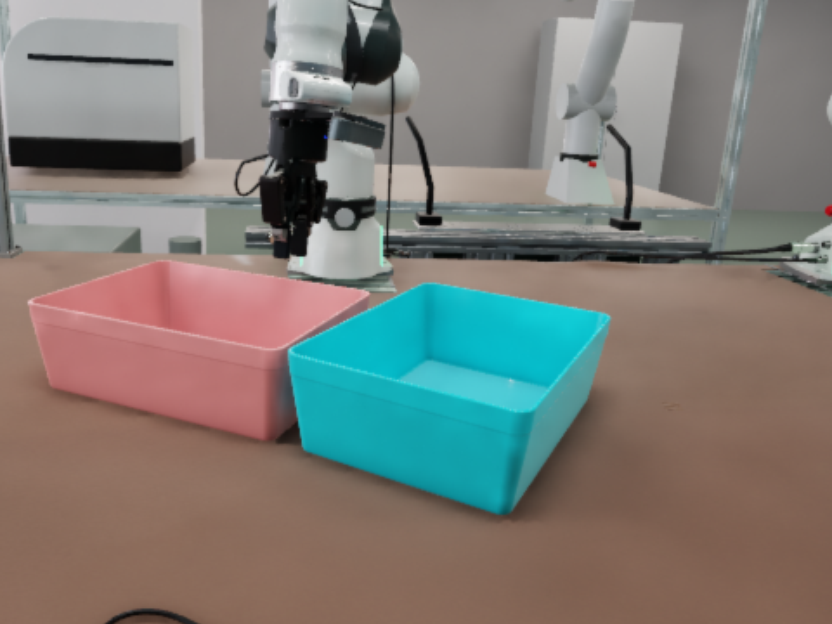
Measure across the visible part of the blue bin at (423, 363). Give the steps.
Physical span ≈ 27.6 cm
Edge pixels: (312, 337), (572, 421)
Span in the image = √((572 − 312)² + (421 − 337)²) = 273 px
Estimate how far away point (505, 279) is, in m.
1.39
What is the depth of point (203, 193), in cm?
232.9
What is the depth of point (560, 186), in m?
2.52
